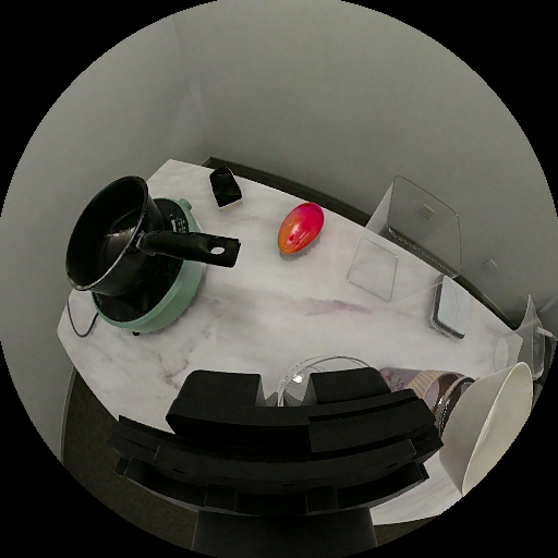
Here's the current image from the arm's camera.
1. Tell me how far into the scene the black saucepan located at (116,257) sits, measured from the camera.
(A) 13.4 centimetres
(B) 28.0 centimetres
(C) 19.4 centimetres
B
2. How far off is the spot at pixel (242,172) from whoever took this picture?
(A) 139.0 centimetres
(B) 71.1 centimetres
A
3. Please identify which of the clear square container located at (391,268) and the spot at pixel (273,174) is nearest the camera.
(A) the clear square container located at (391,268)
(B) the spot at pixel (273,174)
A
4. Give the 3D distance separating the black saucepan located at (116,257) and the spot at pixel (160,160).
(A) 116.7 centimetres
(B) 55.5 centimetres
A
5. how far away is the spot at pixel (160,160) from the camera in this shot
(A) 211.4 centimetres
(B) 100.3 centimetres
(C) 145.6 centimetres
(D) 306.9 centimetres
B
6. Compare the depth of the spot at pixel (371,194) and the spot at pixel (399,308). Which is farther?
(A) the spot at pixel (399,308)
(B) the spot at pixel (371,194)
B
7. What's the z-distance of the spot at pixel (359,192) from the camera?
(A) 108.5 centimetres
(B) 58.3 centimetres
A
